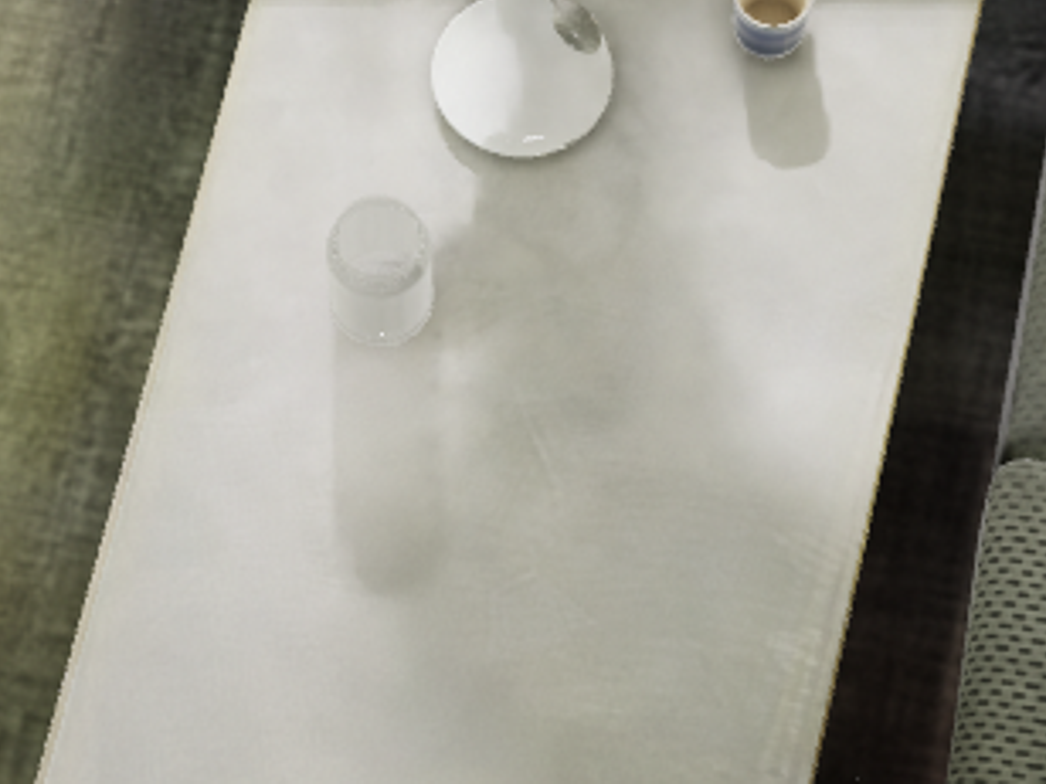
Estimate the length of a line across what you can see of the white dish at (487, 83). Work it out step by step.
Real size ≈ 13.7 cm
Edges: (449, 23), (586, 128)
Apparent size = sqrt((586 - 449)^2 + (128 - 23)^2) = 173 px
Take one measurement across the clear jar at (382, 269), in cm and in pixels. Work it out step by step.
Real size ≈ 7.5 cm
Edges: (329, 273), (430, 266)
Apparent size = sqrt((430 - 329)^2 + (273 - 266)^2) = 101 px
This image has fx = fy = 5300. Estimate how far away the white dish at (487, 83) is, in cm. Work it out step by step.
Depth = focal length * real size / apparent size = 5300 * 13.7 / 173 = 419.7 cm
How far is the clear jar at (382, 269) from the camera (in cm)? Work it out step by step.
Depth = focal length * real size / apparent size = 5300 * 7.5 / 101 = 393.6 cm
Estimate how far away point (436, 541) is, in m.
3.976
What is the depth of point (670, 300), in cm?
404.5
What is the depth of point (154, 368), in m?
4.037
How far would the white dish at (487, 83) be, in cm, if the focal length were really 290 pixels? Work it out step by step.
Depth = focal length * real size / apparent size = 290 * 13.7 / 173 = 23.0 cm
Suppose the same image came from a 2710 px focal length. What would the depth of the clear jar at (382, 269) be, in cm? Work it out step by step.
Depth = focal length * real size / apparent size = 2710 * 7.5 / 101 = 201.2 cm
